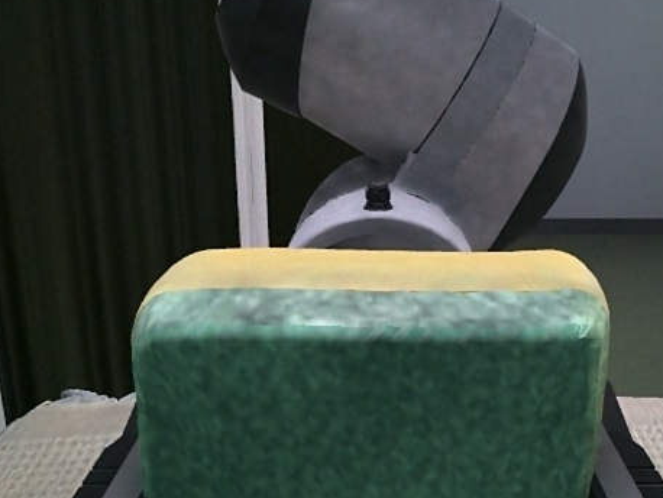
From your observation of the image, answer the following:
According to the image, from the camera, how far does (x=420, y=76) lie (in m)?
0.303

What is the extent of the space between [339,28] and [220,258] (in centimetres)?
20.9

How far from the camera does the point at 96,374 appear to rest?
0.882 m

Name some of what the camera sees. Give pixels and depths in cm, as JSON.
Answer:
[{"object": "green-yellow sponge", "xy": [492, 351], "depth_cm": 9.4}]

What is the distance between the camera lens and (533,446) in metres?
0.097

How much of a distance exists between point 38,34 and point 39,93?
5.8 cm

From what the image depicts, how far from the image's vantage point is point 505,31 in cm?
31.0

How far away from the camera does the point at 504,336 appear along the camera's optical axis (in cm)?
9.4

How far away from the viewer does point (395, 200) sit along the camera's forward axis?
0.295m

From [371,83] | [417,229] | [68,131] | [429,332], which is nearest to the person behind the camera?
[429,332]

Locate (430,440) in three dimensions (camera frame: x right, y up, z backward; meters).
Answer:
(0.013, -0.026, -0.098)

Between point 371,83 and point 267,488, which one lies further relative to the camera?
point 371,83

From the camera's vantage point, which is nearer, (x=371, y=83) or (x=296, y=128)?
(x=371, y=83)

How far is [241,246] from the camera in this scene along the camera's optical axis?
1.255 metres

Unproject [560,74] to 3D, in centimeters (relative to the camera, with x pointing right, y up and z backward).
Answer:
(10.1, 7.7, -31.1)

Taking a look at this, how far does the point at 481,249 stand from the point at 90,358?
2.116 feet

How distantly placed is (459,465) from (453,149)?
0.759 feet

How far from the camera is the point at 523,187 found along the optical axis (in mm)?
320
